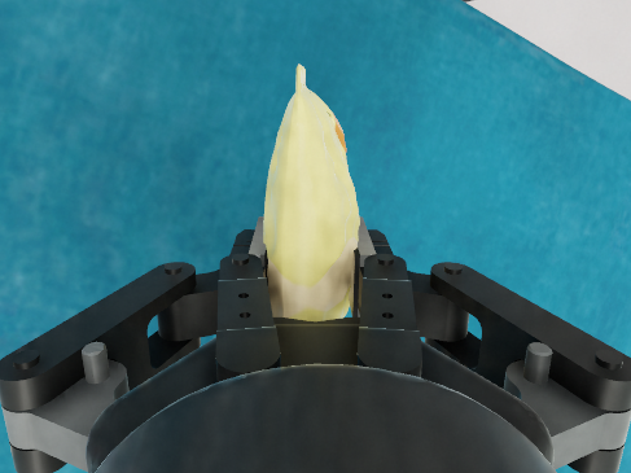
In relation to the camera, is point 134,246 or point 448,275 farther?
point 134,246

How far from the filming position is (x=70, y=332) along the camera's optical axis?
0.399ft

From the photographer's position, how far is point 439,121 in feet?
1.07

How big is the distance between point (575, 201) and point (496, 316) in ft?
0.96

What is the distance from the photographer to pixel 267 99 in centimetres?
28.1

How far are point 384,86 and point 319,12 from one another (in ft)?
0.18

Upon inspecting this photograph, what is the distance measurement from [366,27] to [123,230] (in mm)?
168

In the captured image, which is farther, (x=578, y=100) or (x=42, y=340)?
(x=578, y=100)

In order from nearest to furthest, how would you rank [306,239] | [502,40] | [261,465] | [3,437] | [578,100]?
[261,465]
[306,239]
[3,437]
[502,40]
[578,100]

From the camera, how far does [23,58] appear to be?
0.23 meters

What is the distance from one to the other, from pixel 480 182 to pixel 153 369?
26.3 cm

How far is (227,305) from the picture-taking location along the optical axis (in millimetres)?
124

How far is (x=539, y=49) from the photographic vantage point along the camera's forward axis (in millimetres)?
343

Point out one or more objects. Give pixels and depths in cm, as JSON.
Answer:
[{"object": "yellow snack bag", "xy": [306, 176], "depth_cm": 14.2}]

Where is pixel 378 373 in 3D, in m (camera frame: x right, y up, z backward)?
(0.008, -0.017, -0.068)

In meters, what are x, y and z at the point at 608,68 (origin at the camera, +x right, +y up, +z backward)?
(0.718, 0.414, -1.333)

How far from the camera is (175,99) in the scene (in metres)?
0.26

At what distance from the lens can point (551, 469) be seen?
71 millimetres
